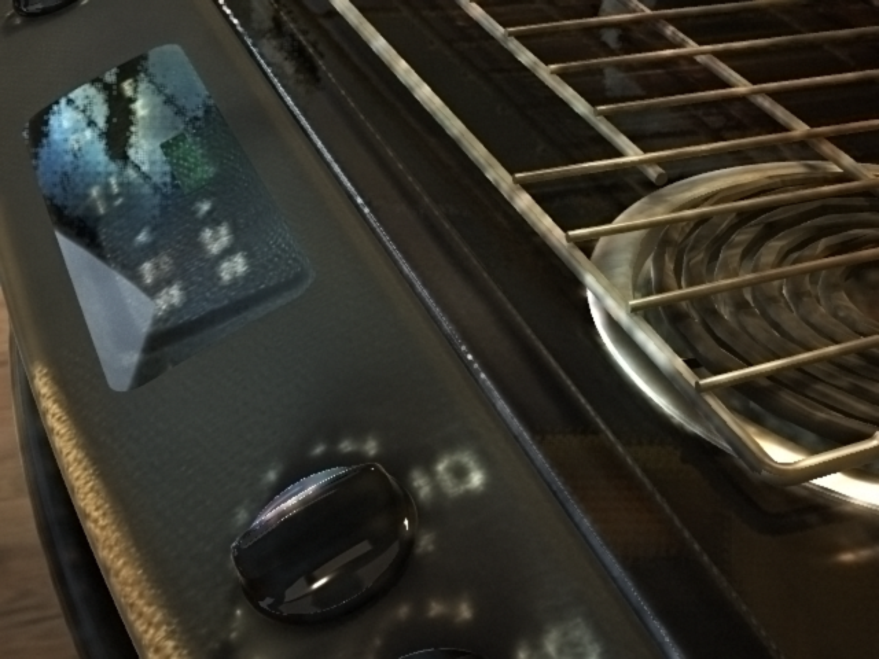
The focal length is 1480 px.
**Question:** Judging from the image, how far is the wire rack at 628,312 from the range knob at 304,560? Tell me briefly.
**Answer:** 0.140m

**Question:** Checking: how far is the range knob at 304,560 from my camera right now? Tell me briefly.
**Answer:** Around 0.409m.

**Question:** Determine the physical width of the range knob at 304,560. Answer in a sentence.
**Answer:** My estimate is 0.054m.

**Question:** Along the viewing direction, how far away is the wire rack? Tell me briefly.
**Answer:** Somewhere near 0.481m.

